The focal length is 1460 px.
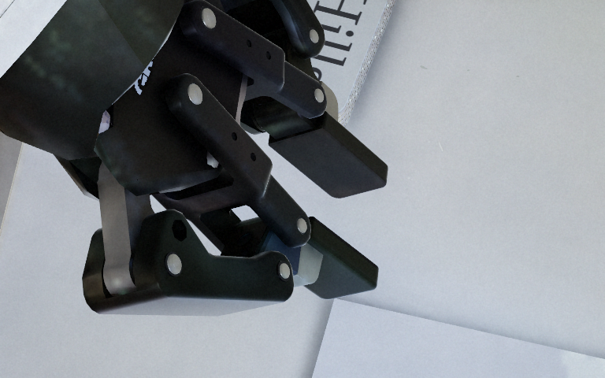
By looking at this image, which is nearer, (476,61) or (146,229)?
(146,229)

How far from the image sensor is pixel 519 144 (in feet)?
1.811

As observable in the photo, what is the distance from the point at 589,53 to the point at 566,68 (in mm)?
12

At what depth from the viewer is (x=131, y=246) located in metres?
0.374

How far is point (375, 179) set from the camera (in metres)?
0.471

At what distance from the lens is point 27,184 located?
21.85 inches

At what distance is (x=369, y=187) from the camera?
18.72 inches

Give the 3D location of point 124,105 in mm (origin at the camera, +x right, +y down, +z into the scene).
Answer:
(-45, -21, 374)

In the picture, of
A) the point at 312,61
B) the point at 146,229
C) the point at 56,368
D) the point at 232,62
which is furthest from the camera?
the point at 312,61

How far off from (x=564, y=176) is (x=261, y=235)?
0.168 meters

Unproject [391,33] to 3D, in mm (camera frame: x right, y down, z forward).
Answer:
(35, -62, 580)

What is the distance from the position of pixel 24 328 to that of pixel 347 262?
14.4 cm

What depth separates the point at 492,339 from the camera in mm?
512

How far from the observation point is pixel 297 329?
1.707 ft

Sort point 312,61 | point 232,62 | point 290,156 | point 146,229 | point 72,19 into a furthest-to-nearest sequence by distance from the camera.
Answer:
point 312,61 > point 290,156 > point 232,62 > point 146,229 > point 72,19

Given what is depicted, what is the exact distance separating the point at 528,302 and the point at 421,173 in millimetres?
65

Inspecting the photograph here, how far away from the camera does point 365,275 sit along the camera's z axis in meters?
0.449

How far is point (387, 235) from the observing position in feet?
1.759

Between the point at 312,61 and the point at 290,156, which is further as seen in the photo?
the point at 312,61

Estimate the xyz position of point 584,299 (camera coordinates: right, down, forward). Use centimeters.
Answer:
(10.0, 3.9, 52.0)

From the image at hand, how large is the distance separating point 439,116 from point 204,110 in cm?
18.7

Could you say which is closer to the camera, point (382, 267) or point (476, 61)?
point (382, 267)
